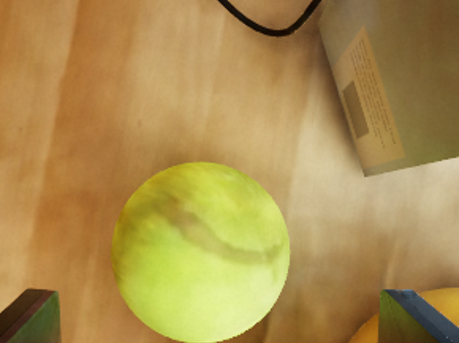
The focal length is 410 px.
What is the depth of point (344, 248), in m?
0.178
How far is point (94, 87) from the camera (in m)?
0.187
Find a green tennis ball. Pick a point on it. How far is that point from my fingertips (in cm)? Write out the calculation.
Where the fingertips would meet: at (218, 307), depth: about 11.3 cm
Green tennis ball: at (225, 250), depth: about 11.9 cm
Ahead = object depth - fingertip depth = 11.9 - 11.3 = 0.6 cm
Right of the fingertips: about 0.2 cm
Down from the fingertips: about -1.5 cm
Total distance = sqrt(ahead^2 + right^2 + down^2) = sqrt(0.6^2 + 0.2^2 + (-1.5)^2) = 1.6 cm
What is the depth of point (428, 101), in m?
0.112
